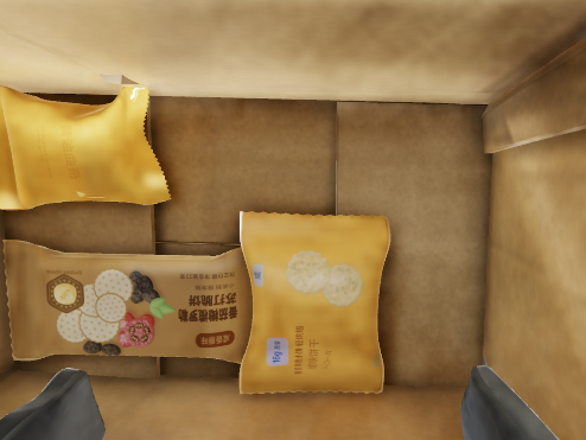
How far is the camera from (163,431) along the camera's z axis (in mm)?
186

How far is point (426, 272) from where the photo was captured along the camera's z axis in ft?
0.671

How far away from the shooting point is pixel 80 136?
0.184m

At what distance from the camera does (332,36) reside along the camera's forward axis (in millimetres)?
119

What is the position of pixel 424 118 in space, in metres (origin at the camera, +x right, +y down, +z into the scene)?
(0.070, -0.054, 0.196)

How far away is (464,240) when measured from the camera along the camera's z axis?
20.1cm

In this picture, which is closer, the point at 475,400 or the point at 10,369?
the point at 475,400

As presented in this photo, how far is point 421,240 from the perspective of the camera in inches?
7.99

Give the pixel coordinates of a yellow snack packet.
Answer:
(327, 259)

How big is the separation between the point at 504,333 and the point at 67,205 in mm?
236

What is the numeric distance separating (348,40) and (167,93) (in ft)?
0.381

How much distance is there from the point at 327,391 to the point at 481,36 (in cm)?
18.6

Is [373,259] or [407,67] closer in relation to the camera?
[407,67]

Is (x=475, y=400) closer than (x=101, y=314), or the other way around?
(x=475, y=400)

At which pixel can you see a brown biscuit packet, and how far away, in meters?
(59, 293), 0.207 meters

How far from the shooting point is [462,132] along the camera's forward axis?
19.5cm

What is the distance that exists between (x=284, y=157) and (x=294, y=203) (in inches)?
1.02

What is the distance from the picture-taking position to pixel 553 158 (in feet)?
0.428

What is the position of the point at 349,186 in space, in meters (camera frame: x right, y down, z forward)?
(0.032, -0.018, 0.204)
